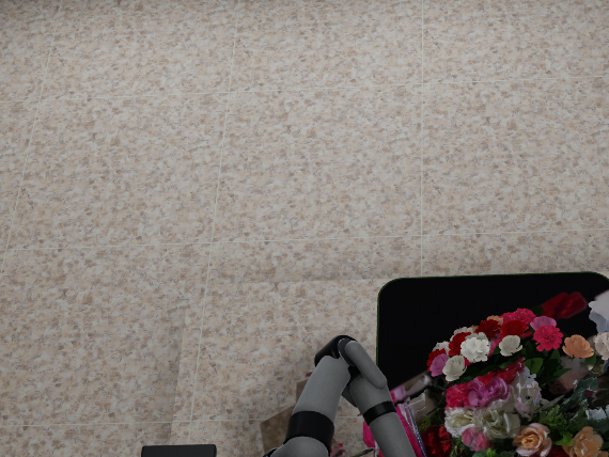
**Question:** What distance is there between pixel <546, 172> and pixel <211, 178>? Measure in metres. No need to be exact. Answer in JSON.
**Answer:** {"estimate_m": 1.0}

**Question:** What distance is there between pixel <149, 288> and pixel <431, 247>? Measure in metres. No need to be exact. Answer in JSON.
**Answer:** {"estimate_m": 0.8}

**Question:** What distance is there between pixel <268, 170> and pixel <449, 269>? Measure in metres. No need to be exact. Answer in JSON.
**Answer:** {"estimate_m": 0.7}

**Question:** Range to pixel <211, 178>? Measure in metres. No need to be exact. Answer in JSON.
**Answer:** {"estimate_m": 4.8}

